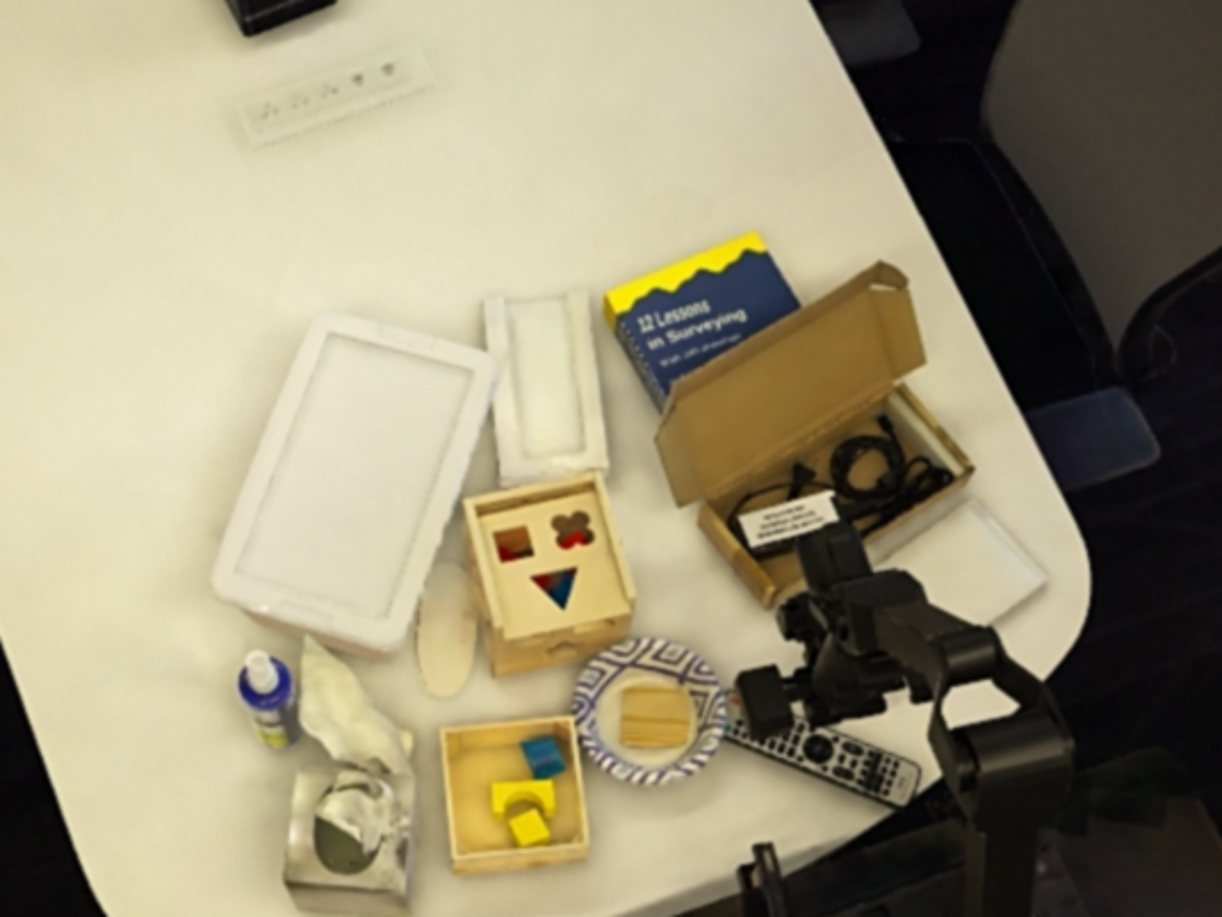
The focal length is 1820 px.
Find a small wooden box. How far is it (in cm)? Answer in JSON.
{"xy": [477, 833], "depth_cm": 179.2}
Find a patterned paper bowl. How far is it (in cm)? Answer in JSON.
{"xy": [646, 671], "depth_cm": 184.4}
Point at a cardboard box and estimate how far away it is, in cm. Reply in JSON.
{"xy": [824, 398], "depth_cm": 188.5}
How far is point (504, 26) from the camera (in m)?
2.17
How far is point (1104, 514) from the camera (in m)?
2.71
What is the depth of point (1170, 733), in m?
2.57
